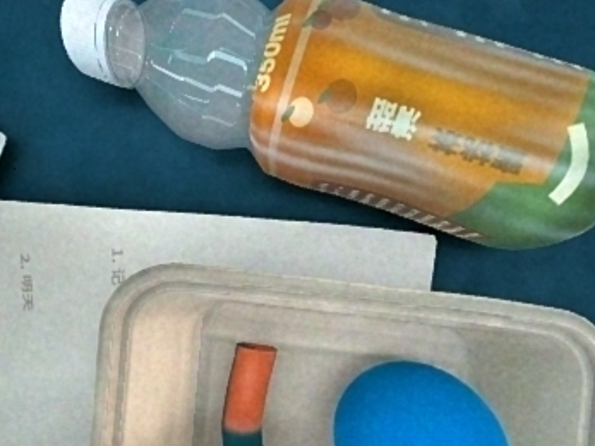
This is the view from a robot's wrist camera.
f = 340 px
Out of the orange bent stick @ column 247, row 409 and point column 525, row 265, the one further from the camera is point column 525, row 265.
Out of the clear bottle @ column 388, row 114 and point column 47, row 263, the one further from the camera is point column 47, row 263.
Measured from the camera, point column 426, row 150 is 12.2 cm away.
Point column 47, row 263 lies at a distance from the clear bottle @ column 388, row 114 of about 16.0 cm.
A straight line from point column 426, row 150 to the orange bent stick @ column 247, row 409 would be 12.0 cm long.
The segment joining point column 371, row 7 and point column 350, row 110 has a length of 3.6 cm.
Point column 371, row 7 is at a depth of 13.0 cm.
